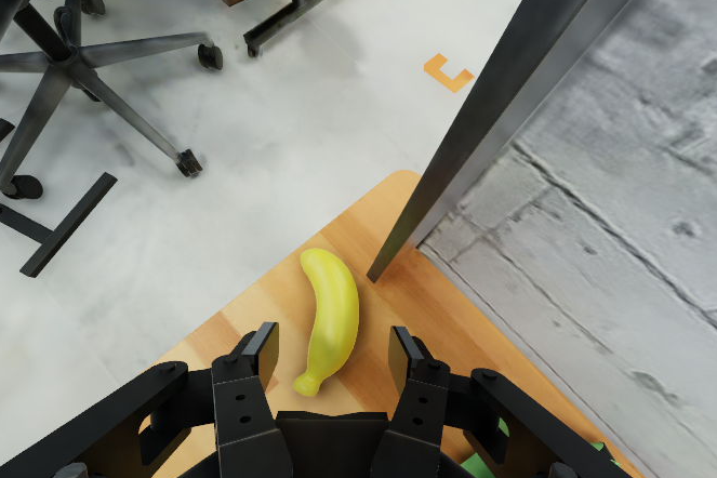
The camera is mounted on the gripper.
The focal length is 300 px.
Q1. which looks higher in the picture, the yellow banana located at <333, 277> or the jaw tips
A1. the yellow banana located at <333, 277>

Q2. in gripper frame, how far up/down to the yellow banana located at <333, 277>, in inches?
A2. up by 1

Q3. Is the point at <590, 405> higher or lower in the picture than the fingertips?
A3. lower

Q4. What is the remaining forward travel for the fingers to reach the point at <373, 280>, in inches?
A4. 3

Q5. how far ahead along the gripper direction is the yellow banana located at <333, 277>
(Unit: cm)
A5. 4

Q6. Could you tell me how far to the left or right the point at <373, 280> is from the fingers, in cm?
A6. right by 3

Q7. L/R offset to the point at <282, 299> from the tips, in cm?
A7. left by 4

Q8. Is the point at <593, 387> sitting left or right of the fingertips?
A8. right

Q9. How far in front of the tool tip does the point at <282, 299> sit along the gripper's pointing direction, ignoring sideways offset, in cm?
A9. 7

